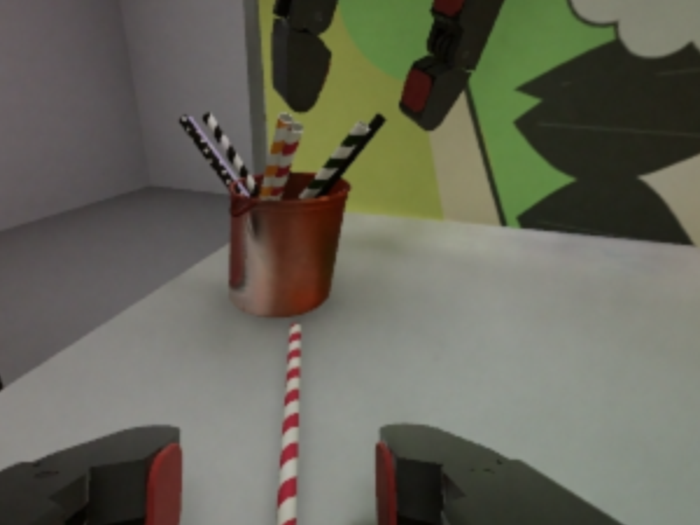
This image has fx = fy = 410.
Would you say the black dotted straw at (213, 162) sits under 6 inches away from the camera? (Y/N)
N
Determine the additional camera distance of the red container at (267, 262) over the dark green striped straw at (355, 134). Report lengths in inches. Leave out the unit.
1.7
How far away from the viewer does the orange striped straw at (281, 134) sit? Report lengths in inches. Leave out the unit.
9.8
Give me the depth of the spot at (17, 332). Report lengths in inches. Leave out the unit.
59.3
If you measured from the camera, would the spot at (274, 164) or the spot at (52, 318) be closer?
spot at (274, 164)
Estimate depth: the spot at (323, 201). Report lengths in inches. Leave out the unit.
12.2
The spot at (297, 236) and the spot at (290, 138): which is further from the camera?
spot at (297, 236)
